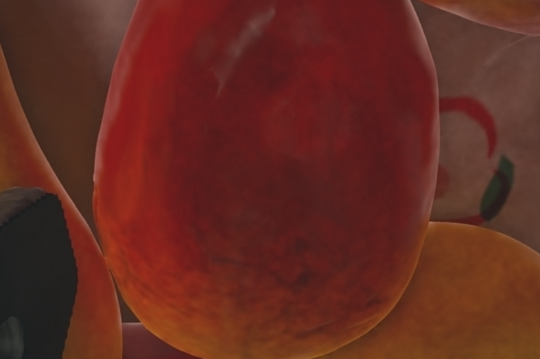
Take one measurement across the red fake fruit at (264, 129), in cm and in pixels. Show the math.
Physical size ≈ 4.6 cm
Edge pixels: (106, 97), (437, 164)
Size in the image = √((437 − 106)² + (164 − 97)²) = 338 px
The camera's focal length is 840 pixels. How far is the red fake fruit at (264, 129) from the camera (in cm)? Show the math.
Depth = focal length × physical size / size in the image = 840 × 4.6 / 338 = 11.4 cm
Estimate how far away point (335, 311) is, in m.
0.123
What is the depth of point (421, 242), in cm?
12.8
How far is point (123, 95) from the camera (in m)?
0.110
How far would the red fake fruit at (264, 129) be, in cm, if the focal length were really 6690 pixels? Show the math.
Depth = focal length × physical size / size in the image = 6690 × 4.6 / 338 = 91.0 cm
